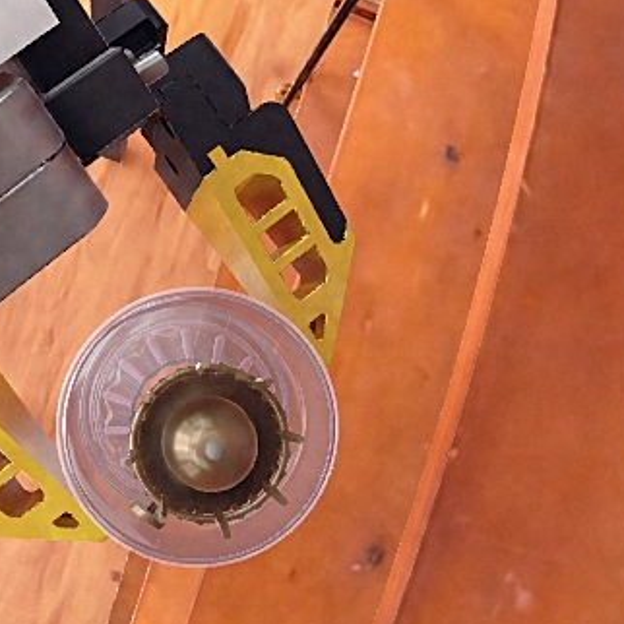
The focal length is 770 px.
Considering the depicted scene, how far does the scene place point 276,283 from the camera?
0.183 m

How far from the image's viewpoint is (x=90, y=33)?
0.107 metres

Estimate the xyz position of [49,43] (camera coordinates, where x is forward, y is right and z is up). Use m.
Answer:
(0.105, -0.039, 0.040)

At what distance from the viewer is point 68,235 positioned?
0.102 meters

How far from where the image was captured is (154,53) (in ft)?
0.360

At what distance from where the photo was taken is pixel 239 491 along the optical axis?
0.153 meters

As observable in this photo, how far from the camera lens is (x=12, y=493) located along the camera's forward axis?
0.186 meters

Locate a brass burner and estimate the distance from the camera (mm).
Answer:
(219, 464), 139 mm

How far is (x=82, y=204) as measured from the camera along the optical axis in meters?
0.102

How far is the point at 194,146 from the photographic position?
0.539 feet

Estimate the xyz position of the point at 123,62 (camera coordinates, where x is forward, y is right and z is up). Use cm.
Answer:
(10.7, -2.8, 3.7)
